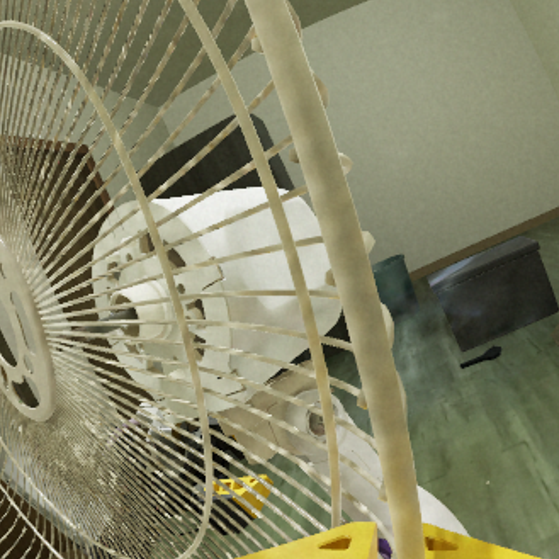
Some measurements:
**Question:** Is pixel (x=265, y=371) less than 5.8 inches out from the lens? Reply YES or NO.
**Answer:** NO

**Question:** Is pixel (x=163, y=315) less than 25 inches out from the lens? Reply YES or NO.
**Answer:** YES

**Question:** Is pixel (x=206, y=337) less than 6 inches out from the lens? Reply YES or NO.
**Answer:** NO

**Question:** Is pixel (x=165, y=388) less than 5 inches out from the lens? Reply YES or NO.
**Answer:** NO

**Question:** Is pixel (x=235, y=410) less than 26 inches out from the lens? Reply YES or NO.
**Answer:** YES

**Question:** Is pixel (x=77, y=427) less than 18 inches out from the lens? Reply YES or NO.
**Answer:** YES

**Question:** Can you tell how far pixel (x=456, y=410) is from the camera?
**Answer:** 69.4 inches

